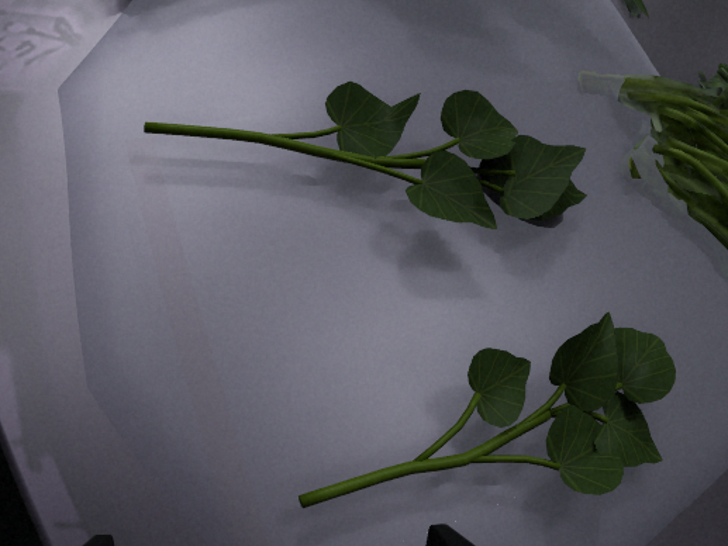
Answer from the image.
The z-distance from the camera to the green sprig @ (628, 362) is 10.4 in.
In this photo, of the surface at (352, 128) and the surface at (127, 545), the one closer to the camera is the surface at (127, 545).
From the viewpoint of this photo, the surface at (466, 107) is 11.7 in away.
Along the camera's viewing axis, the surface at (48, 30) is 11.6 in out.
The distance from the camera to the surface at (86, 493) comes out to 8.1 in.
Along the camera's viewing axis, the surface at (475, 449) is 9.3 in out.
